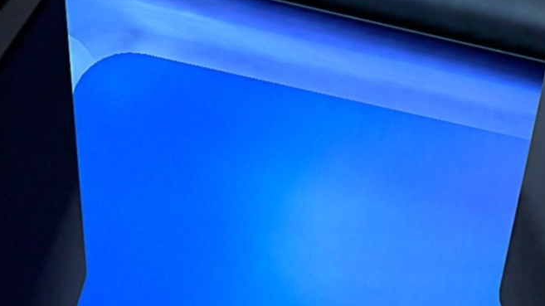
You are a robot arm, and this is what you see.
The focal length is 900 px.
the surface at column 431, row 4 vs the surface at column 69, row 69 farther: surface at column 431, row 4
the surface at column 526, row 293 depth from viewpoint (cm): 7
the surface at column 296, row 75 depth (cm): 20
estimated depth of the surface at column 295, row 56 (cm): 19
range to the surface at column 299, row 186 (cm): 21
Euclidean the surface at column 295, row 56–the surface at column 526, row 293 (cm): 13
